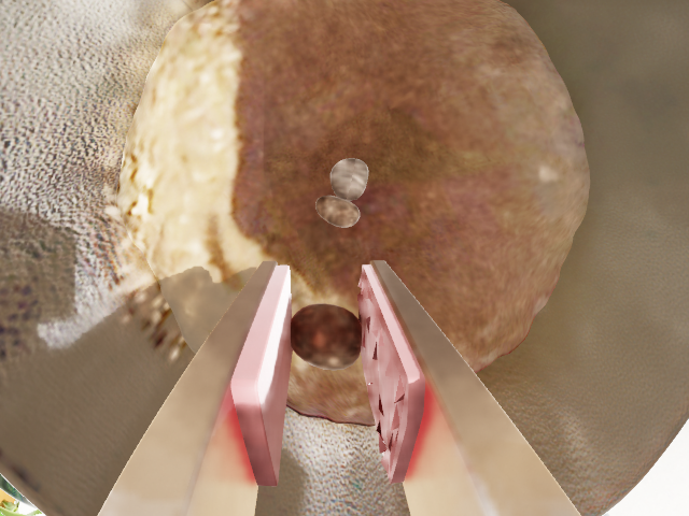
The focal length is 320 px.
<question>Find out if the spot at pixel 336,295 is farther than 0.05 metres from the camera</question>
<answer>yes</answer>
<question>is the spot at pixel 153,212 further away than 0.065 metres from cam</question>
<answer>yes</answer>
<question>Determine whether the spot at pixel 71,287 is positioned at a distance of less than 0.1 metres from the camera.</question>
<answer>yes</answer>
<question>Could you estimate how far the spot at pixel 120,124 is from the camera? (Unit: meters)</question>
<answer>0.076</answer>
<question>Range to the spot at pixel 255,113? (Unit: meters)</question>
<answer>0.096</answer>
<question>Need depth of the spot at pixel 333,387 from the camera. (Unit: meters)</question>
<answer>0.101</answer>
